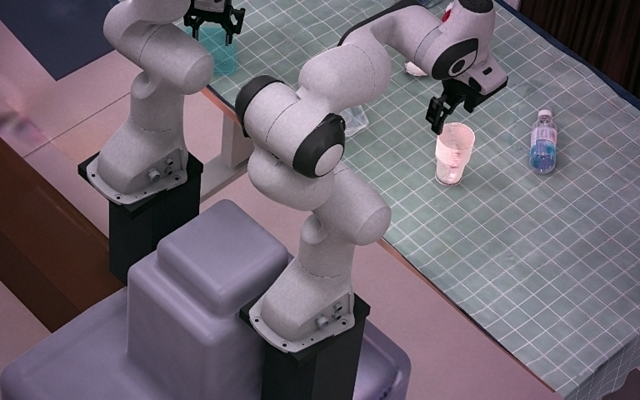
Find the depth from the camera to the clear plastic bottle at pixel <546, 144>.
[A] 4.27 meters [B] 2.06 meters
[A]
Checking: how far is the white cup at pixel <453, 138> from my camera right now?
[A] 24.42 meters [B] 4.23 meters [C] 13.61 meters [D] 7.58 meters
[B]
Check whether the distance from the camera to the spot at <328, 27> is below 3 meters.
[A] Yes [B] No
[B]
